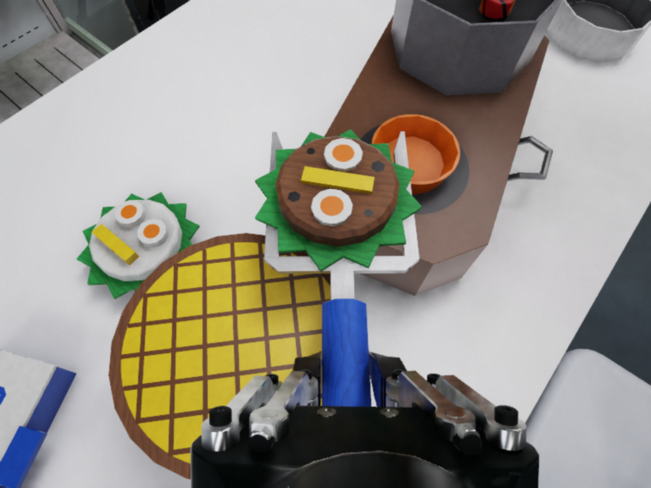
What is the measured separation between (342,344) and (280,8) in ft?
1.687

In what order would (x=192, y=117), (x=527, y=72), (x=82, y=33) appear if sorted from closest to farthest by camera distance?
(x=527, y=72) → (x=192, y=117) → (x=82, y=33)

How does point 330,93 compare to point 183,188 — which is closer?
point 183,188

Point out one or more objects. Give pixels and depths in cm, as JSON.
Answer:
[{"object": "fork", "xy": [337, 387], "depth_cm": 20.4}, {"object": "cheese", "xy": [130, 258], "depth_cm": 35.5}, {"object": "egg slice", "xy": [153, 230], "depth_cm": 36.6}, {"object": "round brown food", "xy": [345, 212], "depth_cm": 25.0}]

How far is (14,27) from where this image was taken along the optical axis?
3.578ft

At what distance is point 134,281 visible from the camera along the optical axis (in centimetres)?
36.8

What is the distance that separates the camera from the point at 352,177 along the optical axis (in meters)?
0.261

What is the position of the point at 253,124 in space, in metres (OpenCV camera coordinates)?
(-0.080, -0.135, 0.479)

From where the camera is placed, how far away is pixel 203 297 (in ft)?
0.954

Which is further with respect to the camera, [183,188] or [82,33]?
[82,33]

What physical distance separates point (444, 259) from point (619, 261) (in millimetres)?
1146

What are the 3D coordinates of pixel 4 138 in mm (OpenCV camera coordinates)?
(-351, -115, 466)

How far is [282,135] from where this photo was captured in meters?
0.471

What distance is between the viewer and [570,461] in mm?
744

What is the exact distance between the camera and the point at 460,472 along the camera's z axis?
0.102m

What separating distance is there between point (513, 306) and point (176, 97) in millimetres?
426

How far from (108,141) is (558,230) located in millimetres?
480

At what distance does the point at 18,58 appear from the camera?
1121mm
